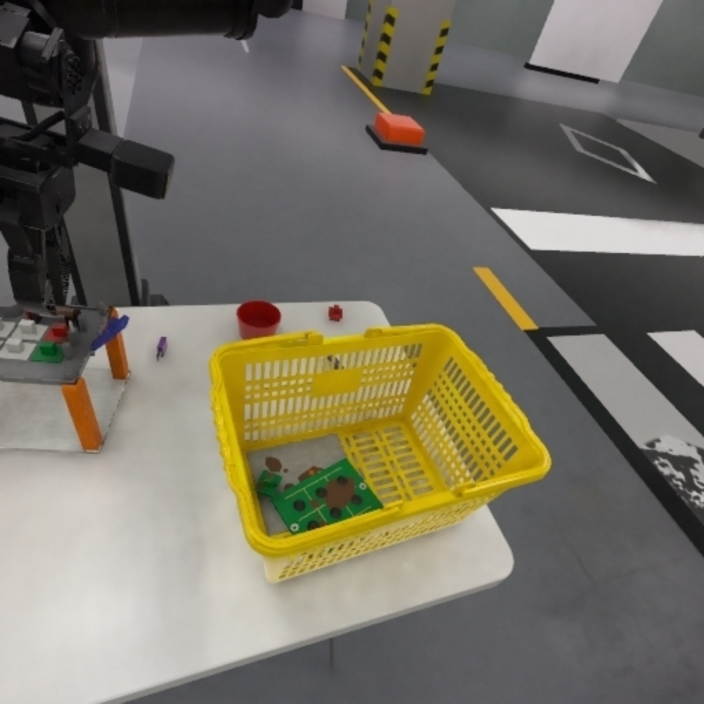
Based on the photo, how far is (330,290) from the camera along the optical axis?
213.2cm

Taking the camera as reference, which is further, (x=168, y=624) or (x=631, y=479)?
(x=631, y=479)

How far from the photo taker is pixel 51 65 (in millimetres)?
344

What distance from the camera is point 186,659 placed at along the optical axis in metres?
0.454

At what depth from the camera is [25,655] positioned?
0.431 m

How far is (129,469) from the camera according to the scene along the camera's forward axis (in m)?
0.587

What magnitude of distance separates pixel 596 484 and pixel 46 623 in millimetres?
1680

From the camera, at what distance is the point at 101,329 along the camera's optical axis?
0.574 meters

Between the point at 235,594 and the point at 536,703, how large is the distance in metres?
1.000

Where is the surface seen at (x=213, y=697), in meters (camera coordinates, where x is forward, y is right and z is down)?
(0.957, -0.301, 0.752)

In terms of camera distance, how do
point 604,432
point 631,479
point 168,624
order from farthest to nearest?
point 604,432 > point 631,479 > point 168,624

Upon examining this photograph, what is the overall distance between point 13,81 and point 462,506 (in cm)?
60.1

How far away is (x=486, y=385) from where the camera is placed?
22.90 inches

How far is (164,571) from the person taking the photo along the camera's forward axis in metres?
0.509

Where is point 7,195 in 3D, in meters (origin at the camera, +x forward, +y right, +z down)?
(0.402, -0.315, -0.143)

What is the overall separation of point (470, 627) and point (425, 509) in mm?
967

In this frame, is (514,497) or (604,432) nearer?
(514,497)
